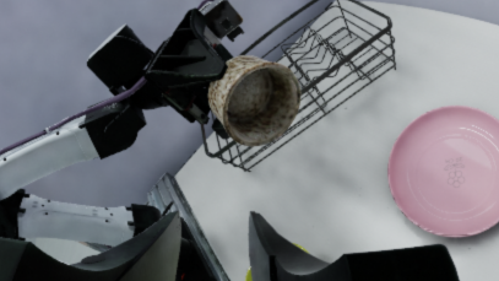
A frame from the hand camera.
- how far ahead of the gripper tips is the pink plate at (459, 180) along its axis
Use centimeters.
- 11.6 cm
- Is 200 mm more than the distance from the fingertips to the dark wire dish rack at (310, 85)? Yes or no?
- no
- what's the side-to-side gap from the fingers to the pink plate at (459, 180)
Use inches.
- 12.8 in to the right
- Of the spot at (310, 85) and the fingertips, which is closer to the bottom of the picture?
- the fingertips
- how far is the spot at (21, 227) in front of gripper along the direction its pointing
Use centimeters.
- 10.5 cm
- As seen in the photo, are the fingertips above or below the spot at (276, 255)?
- above
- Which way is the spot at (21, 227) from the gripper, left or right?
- left
